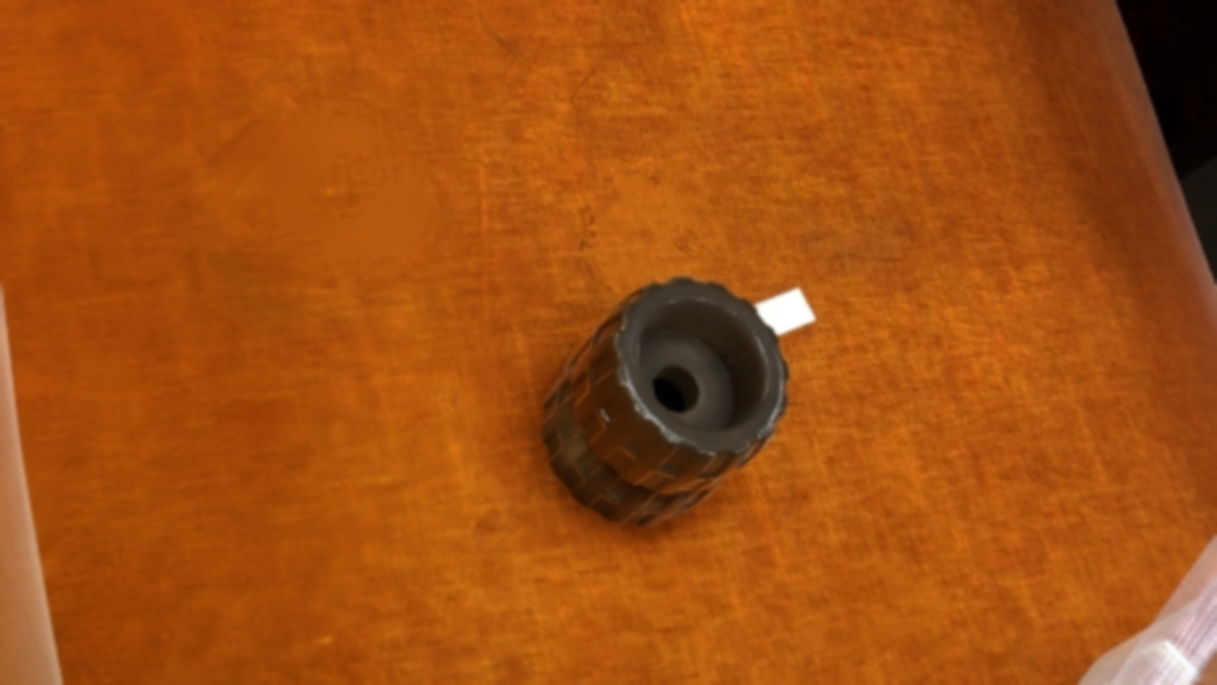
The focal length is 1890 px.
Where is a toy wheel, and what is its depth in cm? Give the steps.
Position in the image: (746, 400)
Edges: (605, 460), (756, 309)
Size in pixels = sqrt((756 - 605)^2 + (460 - 309)^2) = 214 px
Physical size ≈ 6.4 cm
Depth = focal length * physical size / size in pixels = 1890 * 6.4 / 214 = 56.5 cm
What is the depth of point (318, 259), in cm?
59.1
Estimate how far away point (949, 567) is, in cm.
63.7
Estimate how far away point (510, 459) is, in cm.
58.9
